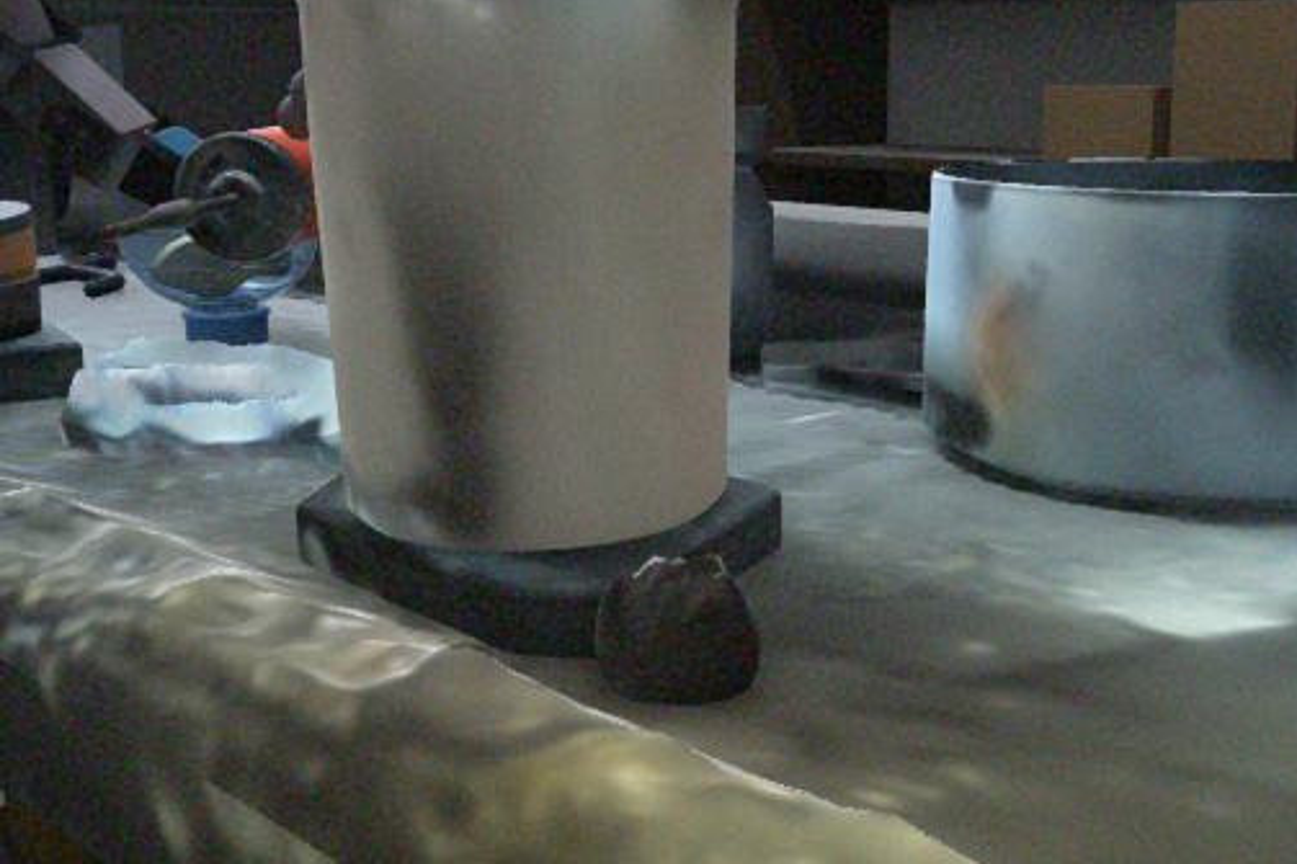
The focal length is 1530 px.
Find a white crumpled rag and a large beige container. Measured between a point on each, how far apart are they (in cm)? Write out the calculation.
White crumpled rag: pixel (220, 380), depth ≈ 45.4 cm
Large beige container: pixel (535, 370), depth ≈ 28.9 cm
Gap across the image ≈ 12.5 cm
Depth gap = 45.4 - 28.9 = 16.5 cm
Distance = √(gap across the image² + depth gap²) = √(12.5² + 16.5²) = 20.7 cm
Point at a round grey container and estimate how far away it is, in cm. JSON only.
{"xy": [1285, 403], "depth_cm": 36.4}
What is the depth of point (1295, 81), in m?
2.110
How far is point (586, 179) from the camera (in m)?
0.281
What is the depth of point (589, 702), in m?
0.258
